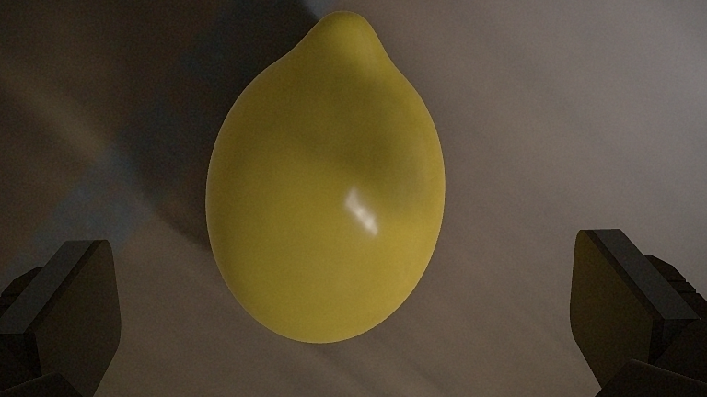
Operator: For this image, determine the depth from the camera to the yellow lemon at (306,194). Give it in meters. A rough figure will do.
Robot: Around 0.18 m
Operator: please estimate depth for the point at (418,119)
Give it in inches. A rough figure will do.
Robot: Around 7 in
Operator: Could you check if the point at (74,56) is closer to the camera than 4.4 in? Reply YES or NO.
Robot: NO
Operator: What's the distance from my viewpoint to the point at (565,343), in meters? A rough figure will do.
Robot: Around 0.26 m
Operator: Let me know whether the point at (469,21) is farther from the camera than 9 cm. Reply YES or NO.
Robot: YES
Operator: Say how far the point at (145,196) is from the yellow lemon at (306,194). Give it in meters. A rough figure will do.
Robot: Around 0.08 m
